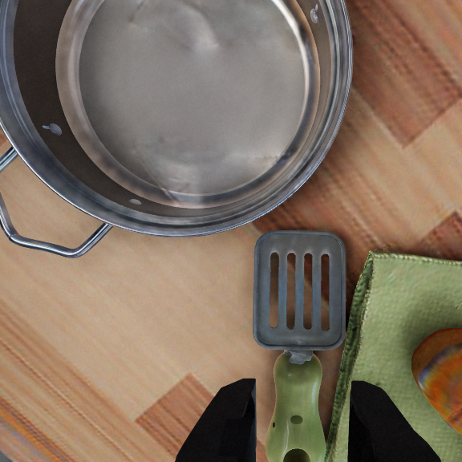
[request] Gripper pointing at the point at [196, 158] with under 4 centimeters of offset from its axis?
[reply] no
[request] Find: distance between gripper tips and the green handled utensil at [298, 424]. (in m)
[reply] roughly 0.015 meters
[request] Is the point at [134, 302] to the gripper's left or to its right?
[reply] left
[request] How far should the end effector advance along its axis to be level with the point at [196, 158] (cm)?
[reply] roughly 2.8 centimeters
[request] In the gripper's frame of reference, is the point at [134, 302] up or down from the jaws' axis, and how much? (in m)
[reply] 0.031 meters up
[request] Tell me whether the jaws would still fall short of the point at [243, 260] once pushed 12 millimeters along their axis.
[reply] yes
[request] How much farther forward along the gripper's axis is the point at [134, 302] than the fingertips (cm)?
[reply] roughly 2.7 centimeters
